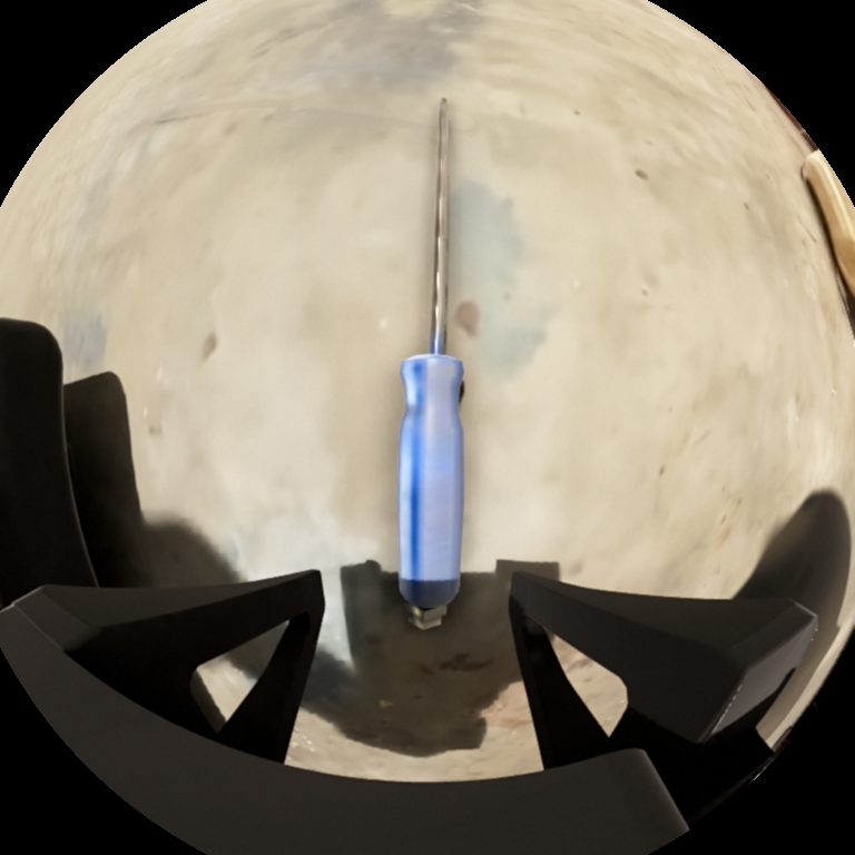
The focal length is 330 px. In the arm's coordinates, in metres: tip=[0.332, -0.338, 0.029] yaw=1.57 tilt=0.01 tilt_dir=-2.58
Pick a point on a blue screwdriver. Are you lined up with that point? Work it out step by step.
Blue screwdriver: at (439, 577)
Spot straight below the gripper: (418, 552)
Gap right in the picture: about 0.008 m
Gap up in the picture: about -0.011 m
Picture right, in the arm's axes = (cos(yaw), sin(yaw)) = (cos(1.57), sin(1.57)) = (0.001, 1.000)
Picture up, in the arm's axes = (-sin(yaw), cos(yaw)) = (-1.000, 0.001)
Move = gap right * picture right + gap up * picture up = 0.008 * (0.001, 1.000) + (-0.011) * (-1.000, 0.001) = (0.011, 0.008) m
New position = tip + move = (0.332, -0.338) + (0.011, 0.008) = (0.343, -0.330) m
Distance to move = sqrt(0.011^2 + 0.008^2) = 0.014 m
Lined up (within 0.02 m)? 0.014 < 0.02, so yes
